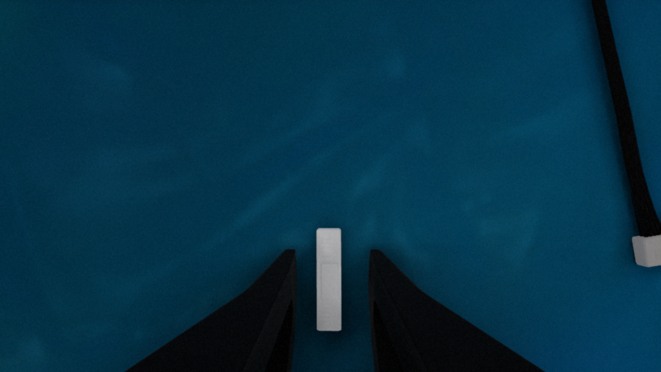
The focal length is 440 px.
Q: Find the distance between the surface at 403,293 and the camera.
A: 5.8 cm
B: 9.2 cm
C: 3.6 cm
D: 2.2 cm
A: B
Q: How far is the surface at 609,29 from me, looking through this camera?
A: 46.9 cm
B: 12.9 cm
C: 24.6 cm
D: 89.4 cm
A: B
Q: depth from camera for the surface at 256,289
A: 18.6 cm
B: 71.4 cm
C: 36.4 cm
D: 9.5 cm
A: D
